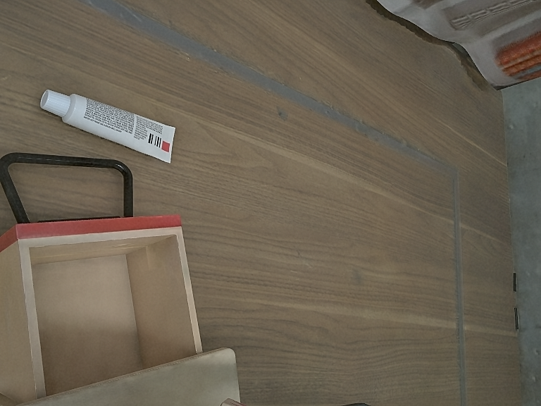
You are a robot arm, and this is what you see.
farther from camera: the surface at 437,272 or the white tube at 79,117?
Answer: the surface at 437,272
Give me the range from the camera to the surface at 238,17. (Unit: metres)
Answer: roughly 0.563 metres
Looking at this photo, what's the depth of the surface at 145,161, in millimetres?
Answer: roughly 454 millimetres
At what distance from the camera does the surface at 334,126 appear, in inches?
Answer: roughly 25.7 inches
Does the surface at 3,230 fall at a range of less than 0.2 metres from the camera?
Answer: no
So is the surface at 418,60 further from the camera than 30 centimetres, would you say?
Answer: yes
